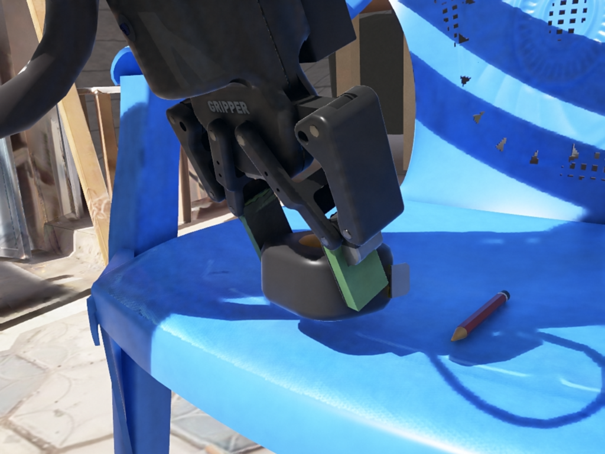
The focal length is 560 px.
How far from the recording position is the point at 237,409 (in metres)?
0.300

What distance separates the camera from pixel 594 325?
31.7 cm

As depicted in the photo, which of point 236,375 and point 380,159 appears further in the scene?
point 236,375

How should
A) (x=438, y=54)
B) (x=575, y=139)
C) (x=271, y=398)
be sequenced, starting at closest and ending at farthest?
(x=271, y=398), (x=575, y=139), (x=438, y=54)

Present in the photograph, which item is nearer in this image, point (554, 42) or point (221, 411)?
point (221, 411)

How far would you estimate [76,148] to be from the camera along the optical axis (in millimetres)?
1401

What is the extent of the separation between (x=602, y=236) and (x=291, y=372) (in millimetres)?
346

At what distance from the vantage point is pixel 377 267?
0.886 ft

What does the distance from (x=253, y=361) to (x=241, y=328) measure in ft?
0.100

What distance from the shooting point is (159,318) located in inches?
14.18

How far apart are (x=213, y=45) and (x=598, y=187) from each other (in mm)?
458

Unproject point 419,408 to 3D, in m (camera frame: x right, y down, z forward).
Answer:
(0.052, 0.081, 0.249)

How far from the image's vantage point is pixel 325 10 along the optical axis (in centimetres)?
24.2

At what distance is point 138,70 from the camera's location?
504 millimetres

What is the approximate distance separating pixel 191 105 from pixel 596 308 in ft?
0.887

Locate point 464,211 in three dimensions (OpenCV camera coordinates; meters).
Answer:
(0.174, -0.017, 0.598)

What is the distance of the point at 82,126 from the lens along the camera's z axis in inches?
56.35

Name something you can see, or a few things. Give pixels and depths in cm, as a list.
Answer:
- red pencil [471, 320]: 31.6 cm
